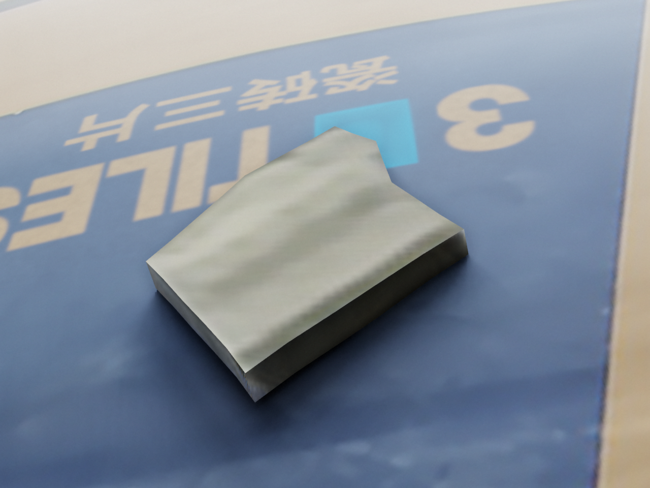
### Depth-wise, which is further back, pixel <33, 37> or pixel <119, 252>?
For pixel <33, 37> versus pixel <119, 252>, the deeper object is pixel <33, 37>.

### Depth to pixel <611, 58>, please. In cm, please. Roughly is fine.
Seen from the camera, pixel <611, 58> lies at a depth of 32 centimeters.

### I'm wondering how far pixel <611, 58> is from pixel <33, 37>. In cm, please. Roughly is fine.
Pixel <33, 37> and pixel <611, 58> are 22 centimeters apart.

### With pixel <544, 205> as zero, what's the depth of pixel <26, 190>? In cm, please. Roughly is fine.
The distance from the camera to pixel <26, 190> exceeds that to pixel <544, 205> by 6 centimeters.

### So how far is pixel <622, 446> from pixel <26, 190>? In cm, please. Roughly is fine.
The vector from pixel <622, 446> to pixel <26, 190> has a length of 19 centimeters.

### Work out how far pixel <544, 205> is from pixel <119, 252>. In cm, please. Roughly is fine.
As the crow flies, pixel <544, 205> to pixel <119, 252> is 10 centimeters.

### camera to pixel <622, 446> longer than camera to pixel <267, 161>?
no

